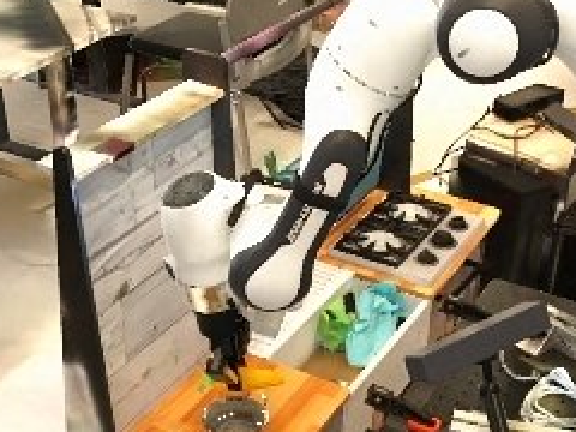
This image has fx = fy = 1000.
Compute the depth of the silver pot at (x=222, y=428) in camera coordinates. I need it in metres. Round it. Format: JSON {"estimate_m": 1.5}
Is the green cloth at (x=339, y=310) more than 3 m from where the picture was taken? Format: JSON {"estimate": false}
Depth order question: does the point at (x=126, y=332) come after the point at (x=394, y=375) going away from the camera? Format: JSON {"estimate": false}
Can you measure the green cloth at (x=339, y=310) to the silver pot at (x=222, y=428)? I need it in metres. Round it. Format: JSON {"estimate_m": 0.4}
Compare the point at (x=392, y=140) with the point at (x=510, y=202): which one is closer to the camera? Format: JSON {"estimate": "point at (x=392, y=140)"}
What's the distance from my viewpoint to the point at (x=387, y=207)? I need it in metres. Round it. Format: JSON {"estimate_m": 2.1}
Out of the point at (x=212, y=265) and the point at (x=399, y=176), which is closer in? Format: JSON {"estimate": "point at (x=212, y=265)"}
Between the point at (x=392, y=140) and the point at (x=212, y=265), what's the distance? I need it in metres. Round it. Format: JSON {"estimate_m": 1.0}
